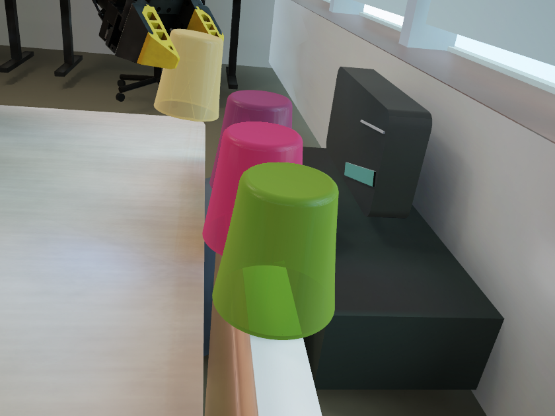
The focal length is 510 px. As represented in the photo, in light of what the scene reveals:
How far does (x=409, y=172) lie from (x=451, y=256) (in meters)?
0.293

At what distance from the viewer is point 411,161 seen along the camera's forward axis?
56.44 inches

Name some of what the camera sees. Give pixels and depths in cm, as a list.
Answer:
- yellow plastic cup (197,75): 52.6 cm
- green plastic cup (282,208): 26.6 cm

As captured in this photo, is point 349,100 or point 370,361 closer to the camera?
point 370,361

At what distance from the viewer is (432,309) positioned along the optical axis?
50.54 inches

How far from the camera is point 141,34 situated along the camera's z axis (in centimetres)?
50.4

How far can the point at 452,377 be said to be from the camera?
4.459 ft

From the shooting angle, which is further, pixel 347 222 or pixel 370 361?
pixel 347 222

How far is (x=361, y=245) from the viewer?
152.6cm

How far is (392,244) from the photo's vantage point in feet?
5.100

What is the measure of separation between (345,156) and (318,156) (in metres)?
0.412

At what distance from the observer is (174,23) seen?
59.4 centimetres

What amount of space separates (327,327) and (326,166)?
3.149 ft

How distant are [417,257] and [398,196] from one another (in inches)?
7.42

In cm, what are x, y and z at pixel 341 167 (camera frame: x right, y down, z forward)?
(22.4, -14.2, 179.9)

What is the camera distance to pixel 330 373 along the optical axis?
4.268 ft

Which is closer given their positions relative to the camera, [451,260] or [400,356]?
[400,356]

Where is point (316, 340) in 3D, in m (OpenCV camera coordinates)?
(0.099, 0.339, 1.315)
